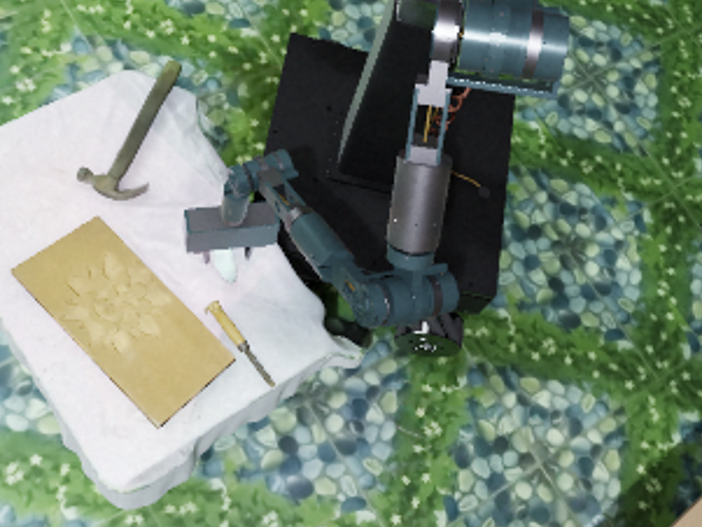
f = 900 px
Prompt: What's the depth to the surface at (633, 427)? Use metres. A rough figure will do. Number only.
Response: 2.2

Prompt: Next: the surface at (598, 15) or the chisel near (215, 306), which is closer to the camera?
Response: chisel near (215, 306)

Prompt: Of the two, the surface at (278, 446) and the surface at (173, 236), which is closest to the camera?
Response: surface at (173, 236)

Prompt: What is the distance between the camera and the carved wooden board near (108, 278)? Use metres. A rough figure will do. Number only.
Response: 1.6

